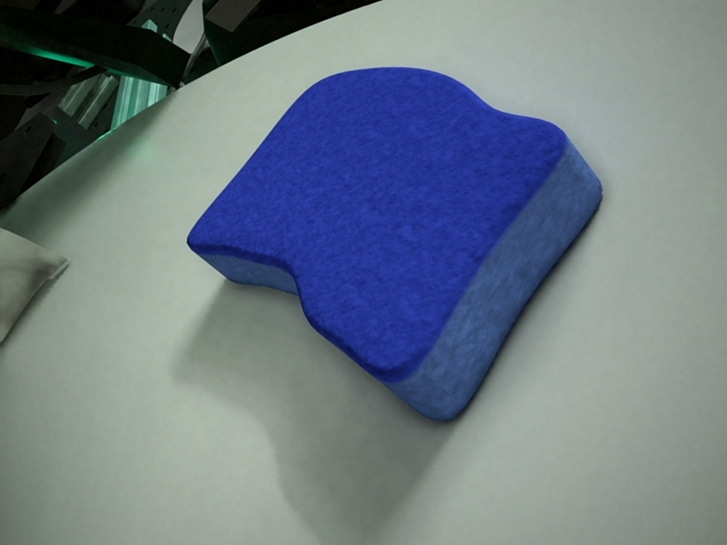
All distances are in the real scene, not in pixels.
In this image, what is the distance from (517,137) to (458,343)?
0.144ft

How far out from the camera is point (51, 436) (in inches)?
10.41

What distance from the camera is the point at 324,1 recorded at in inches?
21.20

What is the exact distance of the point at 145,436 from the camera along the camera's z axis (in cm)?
22.8

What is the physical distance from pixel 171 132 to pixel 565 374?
25.5 centimetres

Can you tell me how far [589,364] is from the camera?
0.482 feet

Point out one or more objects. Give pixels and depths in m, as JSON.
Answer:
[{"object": "blue block", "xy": [404, 220], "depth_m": 0.175}]

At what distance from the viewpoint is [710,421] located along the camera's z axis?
0.126 meters

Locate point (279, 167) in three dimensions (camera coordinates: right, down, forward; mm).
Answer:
(-23, -29, 227)

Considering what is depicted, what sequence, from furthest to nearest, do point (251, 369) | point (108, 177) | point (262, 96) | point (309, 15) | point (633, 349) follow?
point (309, 15)
point (108, 177)
point (262, 96)
point (251, 369)
point (633, 349)

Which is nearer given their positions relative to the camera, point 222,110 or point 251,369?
point 251,369

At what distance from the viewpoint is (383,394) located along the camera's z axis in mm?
177

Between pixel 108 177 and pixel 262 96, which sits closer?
pixel 262 96

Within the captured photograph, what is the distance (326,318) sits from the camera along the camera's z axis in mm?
173

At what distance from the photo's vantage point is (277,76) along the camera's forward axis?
32.0cm

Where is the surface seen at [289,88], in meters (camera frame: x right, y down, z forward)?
(-0.027, -0.067, 0.305)

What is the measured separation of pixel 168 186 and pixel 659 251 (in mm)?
219

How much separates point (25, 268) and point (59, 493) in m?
0.138
